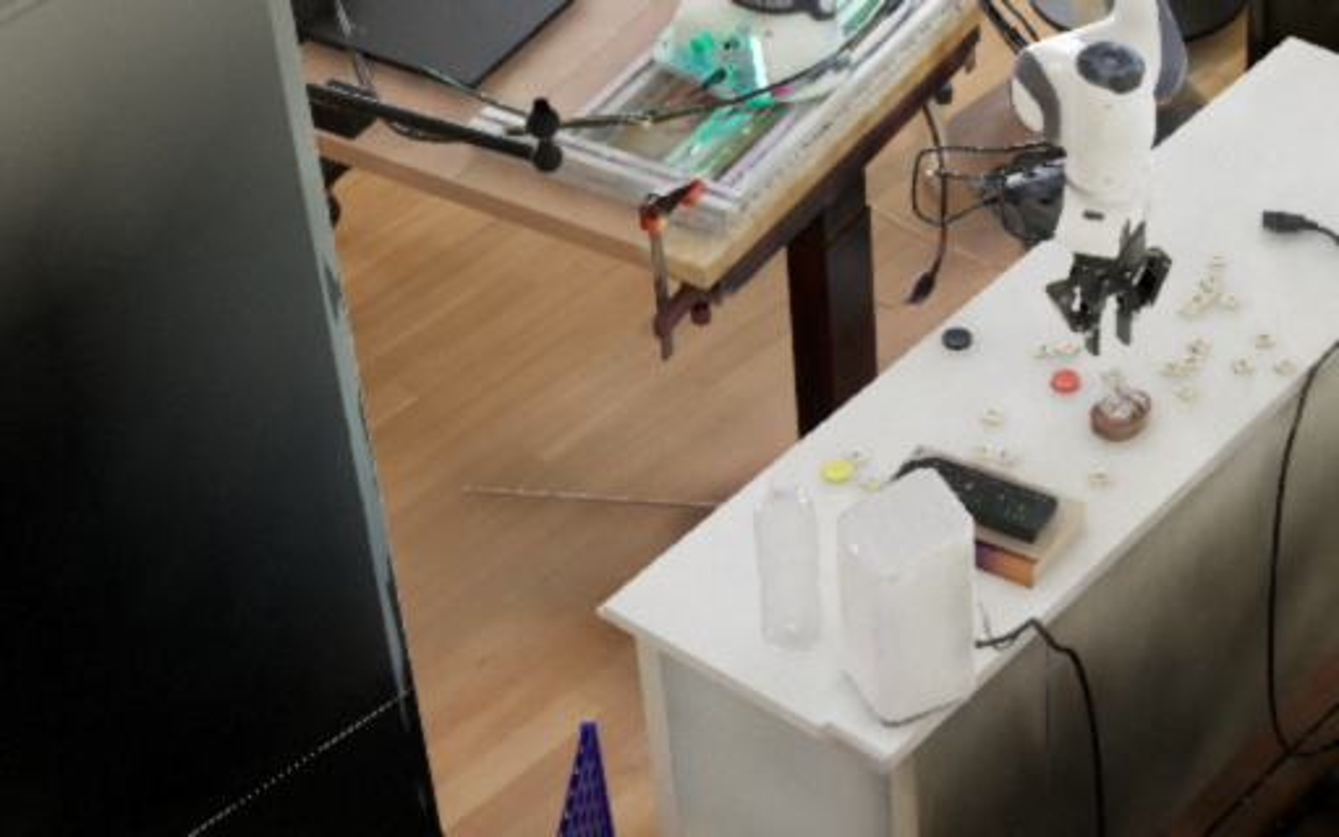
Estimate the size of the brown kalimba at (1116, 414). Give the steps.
Actual size: about 6.0 cm
Edges: (1091, 414), (1150, 414)
Size in pixels = 1150 - 1091 = 59 px
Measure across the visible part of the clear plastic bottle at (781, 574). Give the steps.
Actual size: about 6.0 cm
Edges: (758, 576), (821, 571)
Size in pixels = sqrt((821 - 758)^2 + (576 - 571)^2) = 63 px
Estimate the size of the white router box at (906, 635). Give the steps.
Actual size: about 23.8 cm
Edges: (906, 476), (906, 724)
Size in pixels = 724 - 476 = 248 px
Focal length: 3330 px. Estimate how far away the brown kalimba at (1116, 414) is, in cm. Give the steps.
Distance from the camera = focal length * actual size / size in pixels = 3330 * 6.0 / 59 = 338.6 cm
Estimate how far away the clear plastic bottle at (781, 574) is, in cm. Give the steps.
Distance from the camera = focal length * actual size / size in pixels = 3330 * 6.0 / 63 = 317.1 cm
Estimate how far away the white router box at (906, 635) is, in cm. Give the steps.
Distance from the camera = focal length * actual size / size in pixels = 3330 * 23.8 / 248 = 319.6 cm
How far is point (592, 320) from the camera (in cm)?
464.6
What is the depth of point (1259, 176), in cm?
374.6
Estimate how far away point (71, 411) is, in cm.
214.8
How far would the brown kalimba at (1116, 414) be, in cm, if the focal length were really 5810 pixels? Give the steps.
Distance from the camera = focal length * actual size / size in pixels = 5810 * 6.0 / 59 = 590.8 cm
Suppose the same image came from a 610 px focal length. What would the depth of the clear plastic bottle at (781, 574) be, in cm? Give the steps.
Distance from the camera = focal length * actual size / size in pixels = 610 * 6.0 / 63 = 58.1 cm
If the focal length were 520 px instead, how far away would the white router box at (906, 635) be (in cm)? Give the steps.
Distance from the camera = focal length * actual size / size in pixels = 520 * 23.8 / 248 = 49.9 cm
